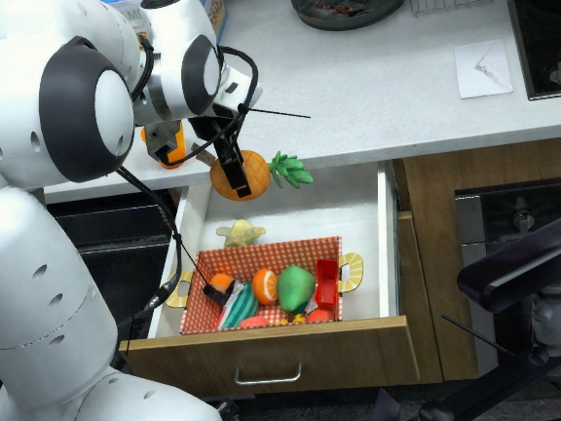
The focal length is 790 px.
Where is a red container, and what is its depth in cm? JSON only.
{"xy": [324, 283], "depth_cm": 134.7}
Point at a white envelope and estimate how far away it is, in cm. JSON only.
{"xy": [491, 78], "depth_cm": 141.8}
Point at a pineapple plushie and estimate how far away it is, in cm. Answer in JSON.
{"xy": [262, 177], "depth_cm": 125.0}
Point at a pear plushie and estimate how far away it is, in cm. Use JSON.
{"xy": [291, 282], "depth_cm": 132.9}
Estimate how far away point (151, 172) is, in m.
1.485
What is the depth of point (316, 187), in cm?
157.9
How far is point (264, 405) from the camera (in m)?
2.099
